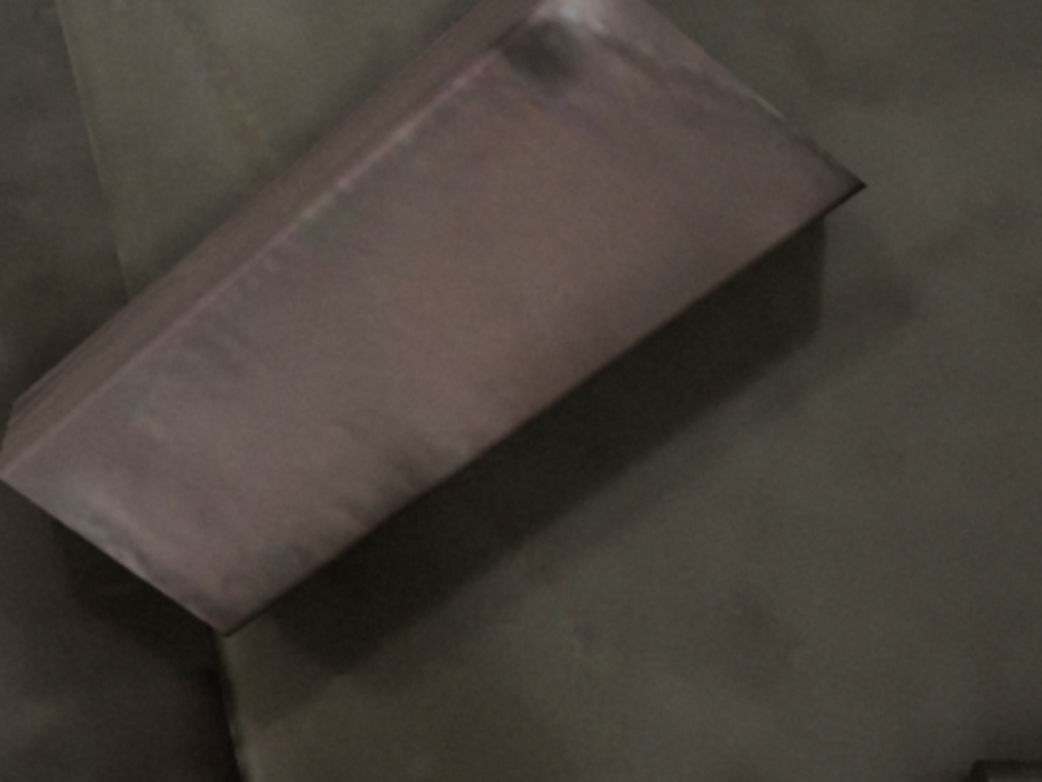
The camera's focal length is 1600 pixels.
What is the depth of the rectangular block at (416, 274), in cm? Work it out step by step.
True size ≈ 14.3 cm
Edge pixels: (65, 526), (716, 61)
Apparent size = √((716 − 65)² + (526 − 61)²) = 800 px
Distance from the camera = focal length × true size / apparent size = 1600 × 14.3 / 800 = 28.6 cm
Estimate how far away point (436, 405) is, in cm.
28.6
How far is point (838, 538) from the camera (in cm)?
34.9
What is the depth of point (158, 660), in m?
0.348
